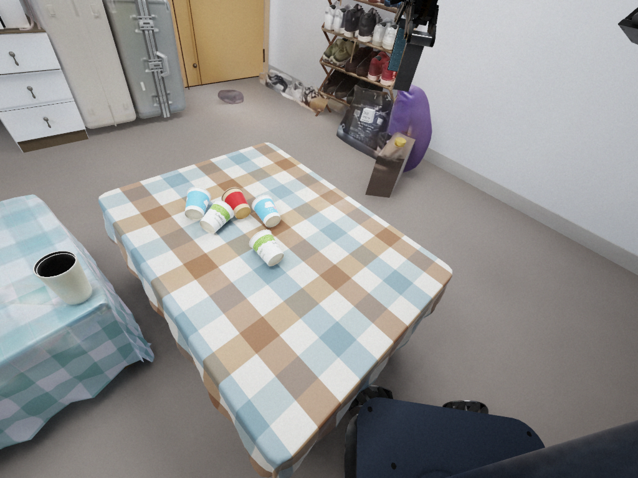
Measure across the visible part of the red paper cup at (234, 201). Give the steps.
True size ≈ 10.0 cm
Edge pixels: (228, 189), (243, 218)
Size in pixels = √((243 - 228)² + (218 - 189)²) = 33 px
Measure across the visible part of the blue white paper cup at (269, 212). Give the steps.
True size ≈ 10.1 cm
Edge pixels: (257, 197), (278, 223)
Size in pixels = √((278 - 257)² + (223 - 197)²) = 33 px
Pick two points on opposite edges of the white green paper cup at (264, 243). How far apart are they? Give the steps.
True size ≈ 10.0 cm
Edge pixels: (256, 234), (280, 260)
Size in pixels = √((280 - 256)² + (260 - 234)²) = 35 px
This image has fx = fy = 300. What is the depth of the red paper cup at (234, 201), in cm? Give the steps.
Depth = focal length · true size / size in pixels = 300 · 10.0 / 33 = 90.9 cm
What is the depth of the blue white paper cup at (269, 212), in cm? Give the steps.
Depth = focal length · true size / size in pixels = 300 · 10.1 / 33 = 91.8 cm
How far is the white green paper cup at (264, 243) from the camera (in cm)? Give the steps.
Depth = focal length · true size / size in pixels = 300 · 10.0 / 35 = 85.7 cm
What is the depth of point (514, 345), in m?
1.28
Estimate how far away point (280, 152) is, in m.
1.25
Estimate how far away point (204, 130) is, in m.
2.15
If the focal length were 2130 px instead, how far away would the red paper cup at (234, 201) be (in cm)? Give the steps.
Depth = focal length · true size / size in pixels = 2130 · 10.0 / 33 = 645.5 cm
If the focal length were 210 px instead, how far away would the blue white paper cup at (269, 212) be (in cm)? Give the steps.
Depth = focal length · true size / size in pixels = 210 · 10.1 / 33 = 64.3 cm
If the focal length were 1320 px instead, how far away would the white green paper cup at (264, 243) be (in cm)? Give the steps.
Depth = focal length · true size / size in pixels = 1320 · 10.0 / 35 = 377.1 cm
